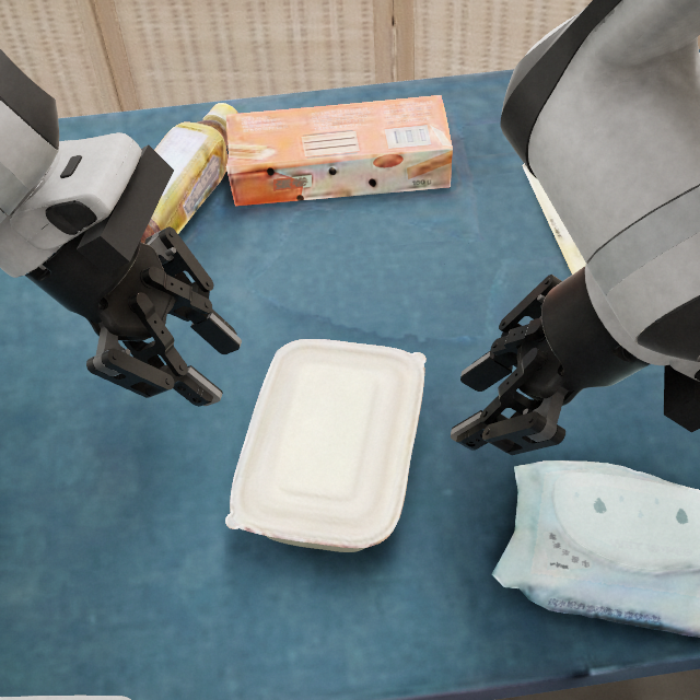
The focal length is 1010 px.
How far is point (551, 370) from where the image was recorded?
65.7cm

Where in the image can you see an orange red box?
[365,149]

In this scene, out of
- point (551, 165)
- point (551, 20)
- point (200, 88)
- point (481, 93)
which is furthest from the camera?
point (200, 88)

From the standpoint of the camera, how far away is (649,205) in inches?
18.30

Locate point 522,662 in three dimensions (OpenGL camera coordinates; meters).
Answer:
(0.123, -0.223, -0.720)

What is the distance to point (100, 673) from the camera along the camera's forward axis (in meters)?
0.729

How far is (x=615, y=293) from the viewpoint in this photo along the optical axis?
19.38 inches

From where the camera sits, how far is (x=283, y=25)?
5.538 feet

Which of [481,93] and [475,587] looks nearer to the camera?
[475,587]

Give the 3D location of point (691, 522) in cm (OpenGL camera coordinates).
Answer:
(25.2, -12.7, -74.2)

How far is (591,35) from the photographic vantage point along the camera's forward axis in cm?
45.5

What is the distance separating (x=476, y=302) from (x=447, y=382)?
0.099 m

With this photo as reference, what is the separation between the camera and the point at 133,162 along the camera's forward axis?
651mm

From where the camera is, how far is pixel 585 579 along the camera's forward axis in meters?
0.731

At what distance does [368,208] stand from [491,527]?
384mm

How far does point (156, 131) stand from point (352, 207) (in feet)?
0.844

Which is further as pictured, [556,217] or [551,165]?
[556,217]

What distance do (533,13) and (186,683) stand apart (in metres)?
1.209
